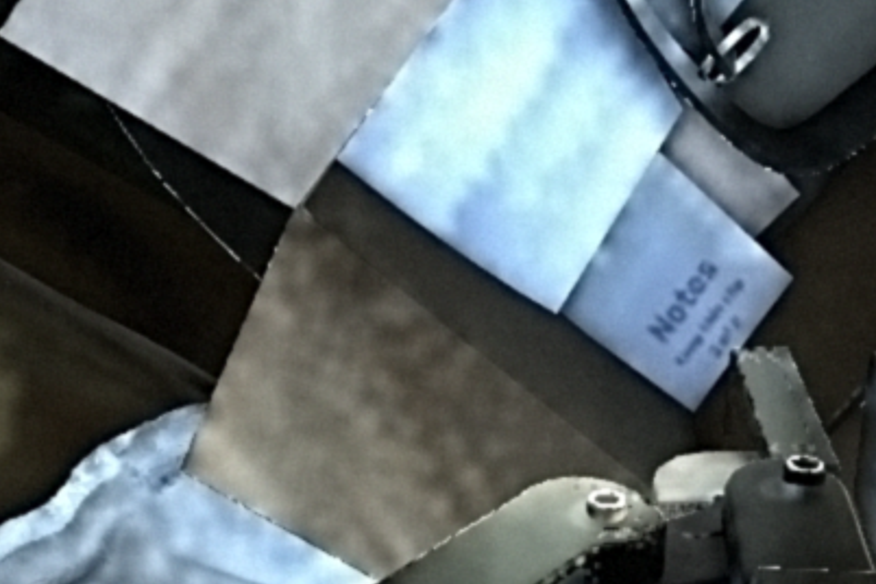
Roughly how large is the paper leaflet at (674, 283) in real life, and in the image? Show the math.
Physical size ≈ 7.9 cm
Edges: (620, 357), (725, 215)
Size in the image = √((725 − 620)² + (357 − 215)²) = 177 px
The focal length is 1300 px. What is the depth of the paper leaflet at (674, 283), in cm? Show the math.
Depth = focal length × physical size ÷ size in the image = 1300 × 7.9 ÷ 177 = 58.0 cm
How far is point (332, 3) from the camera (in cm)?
41.5
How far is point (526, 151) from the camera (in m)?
0.55
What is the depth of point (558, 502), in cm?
12.2
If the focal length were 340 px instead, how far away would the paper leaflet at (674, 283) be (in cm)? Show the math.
Depth = focal length × physical size ÷ size in the image = 340 × 7.9 ÷ 177 = 15.2 cm
